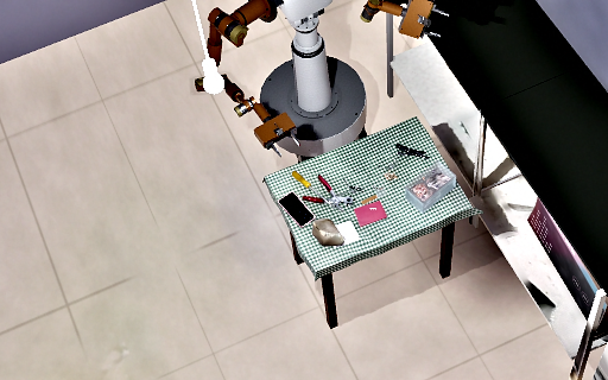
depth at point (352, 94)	5.33 m
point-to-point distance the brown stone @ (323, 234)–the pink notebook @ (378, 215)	0.28 m
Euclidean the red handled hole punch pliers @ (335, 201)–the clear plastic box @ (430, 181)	0.42 m
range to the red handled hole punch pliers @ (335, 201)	4.54 m
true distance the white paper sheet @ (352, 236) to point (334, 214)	0.14 m
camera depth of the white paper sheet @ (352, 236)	4.46 m
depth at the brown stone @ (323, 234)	4.38 m
